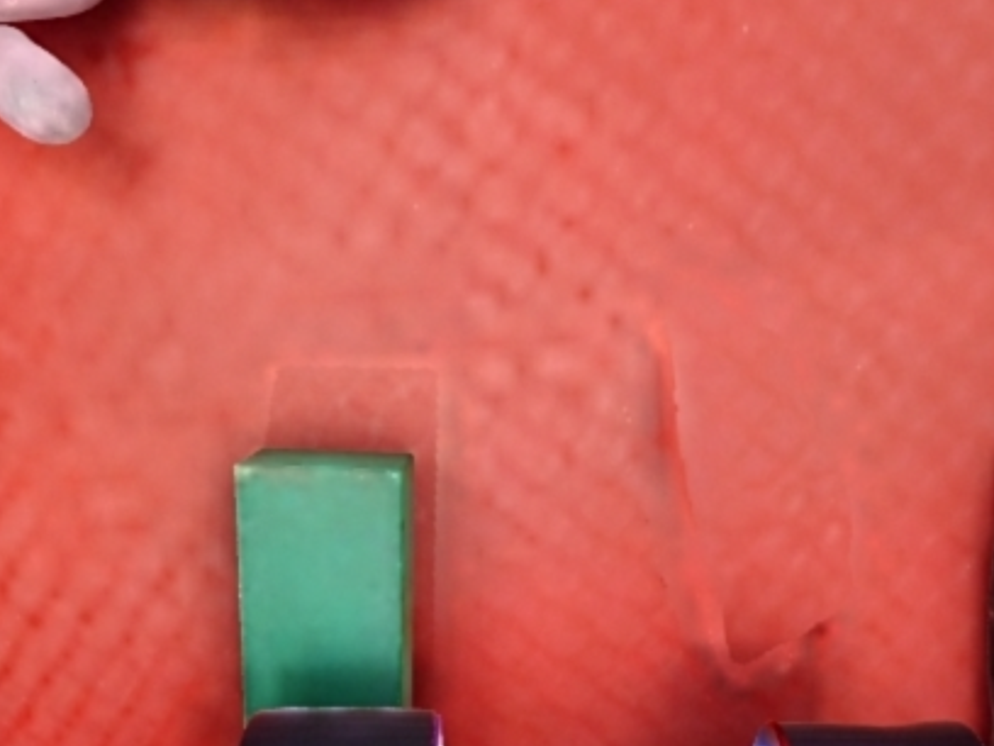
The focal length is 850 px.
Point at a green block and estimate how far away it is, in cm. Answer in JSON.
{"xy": [305, 605], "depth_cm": 14.8}
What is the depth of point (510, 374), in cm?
15.3
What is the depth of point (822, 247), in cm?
14.9
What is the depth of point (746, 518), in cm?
16.0
